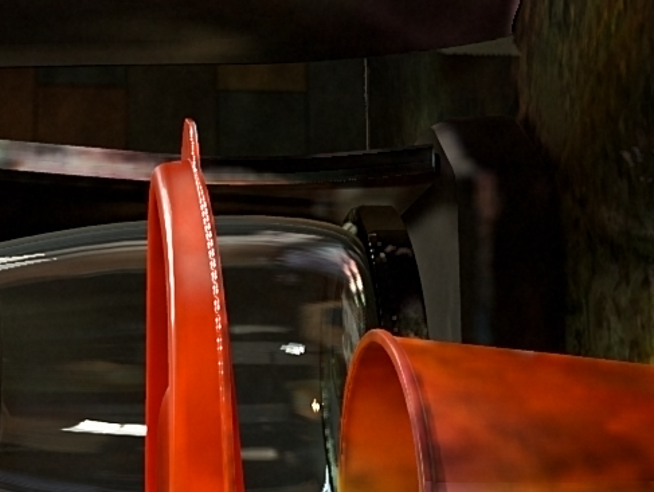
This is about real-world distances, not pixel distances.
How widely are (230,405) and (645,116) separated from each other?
186 millimetres

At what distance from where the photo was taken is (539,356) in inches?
9.36

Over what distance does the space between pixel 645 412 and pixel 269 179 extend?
0.18 meters

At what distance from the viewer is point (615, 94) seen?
0.32 m

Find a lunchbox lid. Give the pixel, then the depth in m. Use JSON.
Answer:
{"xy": [194, 481], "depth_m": 0.149}

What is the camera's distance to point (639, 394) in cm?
22.9

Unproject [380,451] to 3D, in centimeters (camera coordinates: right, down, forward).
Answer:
(1.3, 5.1, 27.6)

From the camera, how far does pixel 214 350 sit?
167 mm

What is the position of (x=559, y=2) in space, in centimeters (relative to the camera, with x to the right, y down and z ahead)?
(7.3, -7.7, 36.6)

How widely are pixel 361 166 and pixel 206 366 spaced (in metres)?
0.22

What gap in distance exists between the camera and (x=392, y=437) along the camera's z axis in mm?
276

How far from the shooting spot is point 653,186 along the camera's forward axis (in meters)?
0.30

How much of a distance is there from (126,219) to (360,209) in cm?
9.2

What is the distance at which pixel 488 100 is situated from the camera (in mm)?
431

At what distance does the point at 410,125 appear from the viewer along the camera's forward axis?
21.33 inches
